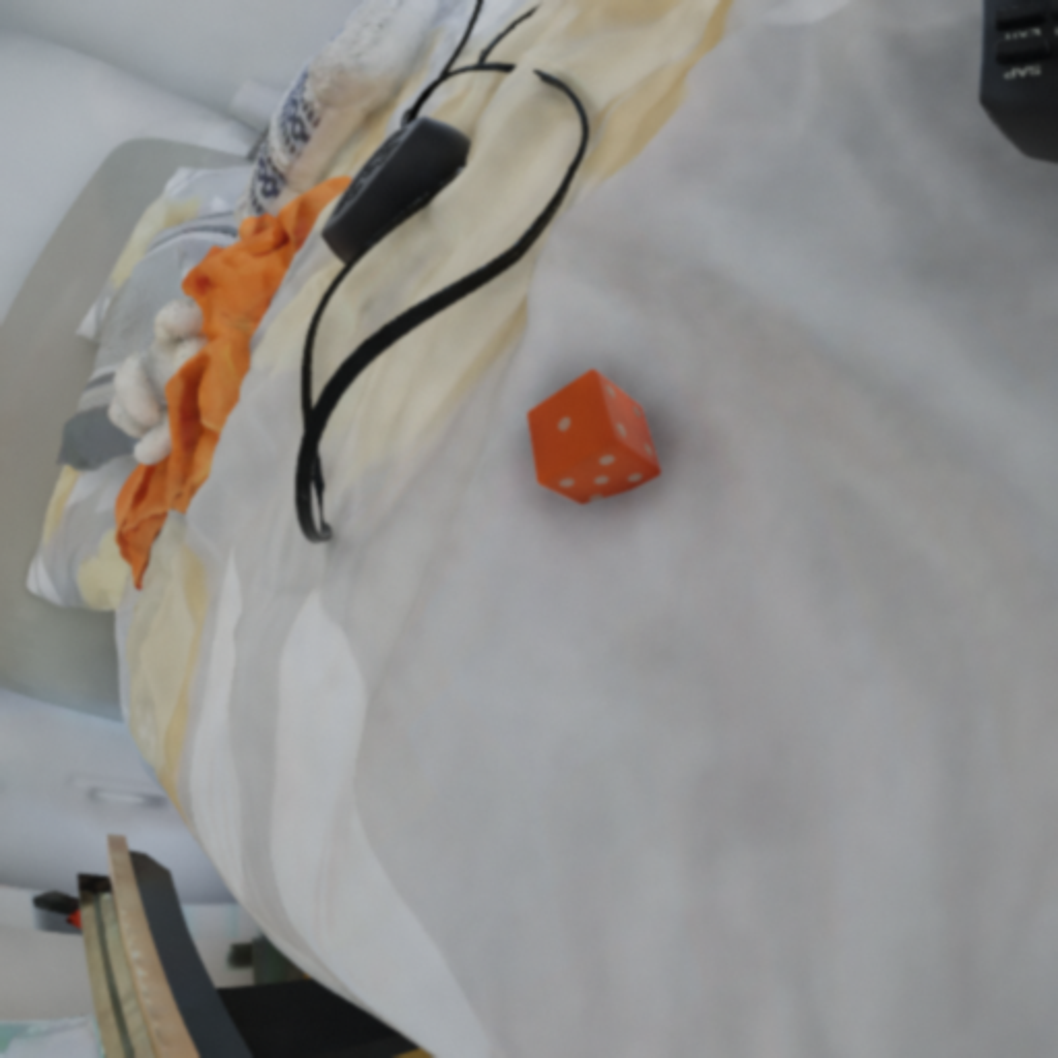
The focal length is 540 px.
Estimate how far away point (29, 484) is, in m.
0.913
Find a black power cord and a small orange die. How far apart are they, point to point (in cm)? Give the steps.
Black power cord: pixel (397, 327), depth ≈ 12.4 cm
Small orange die: pixel (606, 445), depth ≈ 8.2 cm
Difference across the image ≈ 5.7 cm
Depth difference = 12.4 - 8.2 = 4.2 cm
Straight-line distance = sqrt(difference across the image^2 + depth difference^2) = sqrt(5.7^2 + 4.2^2) = 7.1 cm
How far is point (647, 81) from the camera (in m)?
0.142
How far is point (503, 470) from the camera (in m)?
0.104
